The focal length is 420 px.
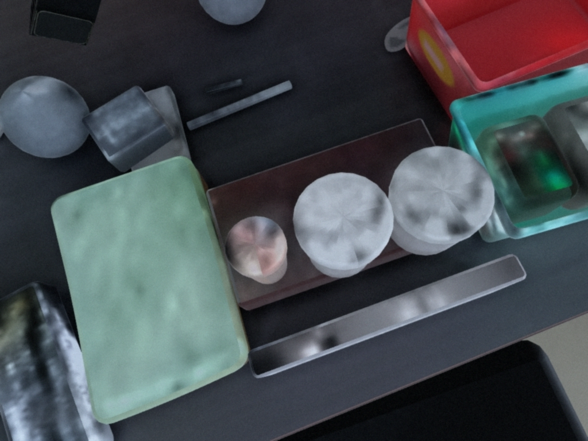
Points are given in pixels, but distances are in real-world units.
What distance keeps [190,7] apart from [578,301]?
1.203 feet

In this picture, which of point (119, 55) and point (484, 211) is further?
point (119, 55)

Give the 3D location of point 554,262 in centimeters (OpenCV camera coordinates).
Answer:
(16.8, 2.7, 26.9)

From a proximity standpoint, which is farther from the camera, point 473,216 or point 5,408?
point 5,408

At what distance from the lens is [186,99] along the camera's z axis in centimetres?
32.8

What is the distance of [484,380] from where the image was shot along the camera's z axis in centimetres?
46.9

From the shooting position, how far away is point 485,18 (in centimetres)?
32.7

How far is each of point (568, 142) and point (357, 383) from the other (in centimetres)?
19.4

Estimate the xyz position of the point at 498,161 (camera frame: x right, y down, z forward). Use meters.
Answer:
(0.122, -0.035, 0.248)

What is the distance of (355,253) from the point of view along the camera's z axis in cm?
19.4

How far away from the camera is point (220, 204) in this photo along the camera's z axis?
26.9 cm

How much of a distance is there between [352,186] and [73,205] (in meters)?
0.17

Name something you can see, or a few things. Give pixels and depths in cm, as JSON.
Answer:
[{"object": "pale green block", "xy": [139, 309], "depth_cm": 23.6}, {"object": "grey ball", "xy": [30, 114], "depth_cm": 27.0}, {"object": "small grey box", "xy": [123, 134], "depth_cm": 28.4}, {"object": "long thin rectangular bar", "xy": [340, 331], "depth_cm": 21.7}]

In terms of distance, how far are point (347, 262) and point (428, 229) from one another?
0.04 meters

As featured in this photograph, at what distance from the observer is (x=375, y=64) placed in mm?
325

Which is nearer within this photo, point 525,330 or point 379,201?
point 379,201

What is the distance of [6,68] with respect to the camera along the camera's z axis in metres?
0.35

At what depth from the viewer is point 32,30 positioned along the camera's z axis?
214 millimetres
